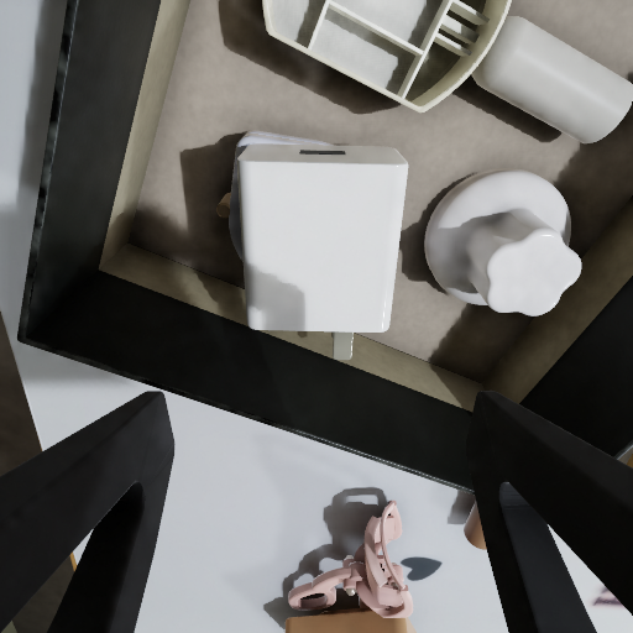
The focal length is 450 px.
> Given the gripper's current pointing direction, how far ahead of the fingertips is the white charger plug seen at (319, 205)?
The white charger plug seen at (319, 205): 5.4cm.
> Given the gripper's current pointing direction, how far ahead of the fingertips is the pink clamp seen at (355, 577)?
The pink clamp seen at (355, 577): 7.7cm.
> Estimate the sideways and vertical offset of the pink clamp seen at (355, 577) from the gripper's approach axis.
Move 2.0cm to the right and 18.3cm down.
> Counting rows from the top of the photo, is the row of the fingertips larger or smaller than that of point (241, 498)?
The row number is smaller for the fingertips.
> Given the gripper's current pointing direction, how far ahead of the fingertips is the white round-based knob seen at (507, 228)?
The white round-based knob seen at (507, 228): 7.4cm.
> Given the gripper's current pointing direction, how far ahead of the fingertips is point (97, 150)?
Point (97, 150): 5.3cm.
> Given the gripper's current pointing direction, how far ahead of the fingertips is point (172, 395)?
Point (172, 395): 10.1cm.
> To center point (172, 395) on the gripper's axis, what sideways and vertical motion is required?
Shift 6.7cm to the left and 7.9cm down.
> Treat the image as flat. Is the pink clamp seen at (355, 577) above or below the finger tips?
The pink clamp seen at (355, 577) appears below the finger tips in the image.
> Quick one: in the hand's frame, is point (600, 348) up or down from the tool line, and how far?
Shift 2.7cm down.
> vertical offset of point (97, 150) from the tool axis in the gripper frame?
Move 3.7cm up.
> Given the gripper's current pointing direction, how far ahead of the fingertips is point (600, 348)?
Point (600, 348): 6.2cm.
